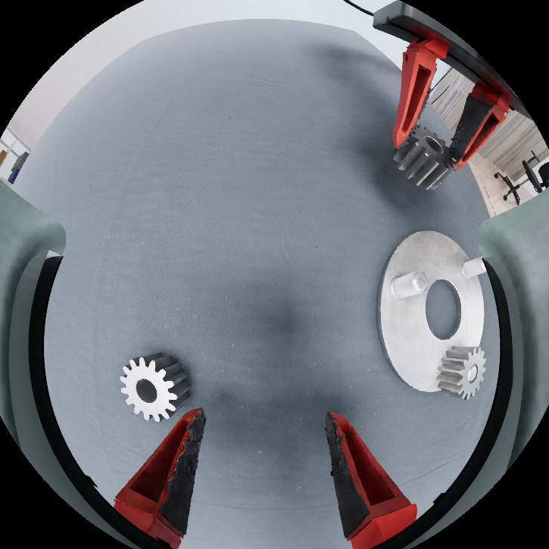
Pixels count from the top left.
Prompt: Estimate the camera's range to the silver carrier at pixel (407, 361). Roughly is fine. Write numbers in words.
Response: Twelve centimetres

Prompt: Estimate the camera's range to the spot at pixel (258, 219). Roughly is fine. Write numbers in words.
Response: Fifteen centimetres

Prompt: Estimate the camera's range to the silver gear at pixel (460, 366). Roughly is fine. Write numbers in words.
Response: Ten centimetres

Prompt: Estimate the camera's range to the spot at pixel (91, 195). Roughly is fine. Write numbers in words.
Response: Fifteen centimetres

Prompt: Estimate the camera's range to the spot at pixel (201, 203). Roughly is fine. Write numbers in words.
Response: Fifteen centimetres

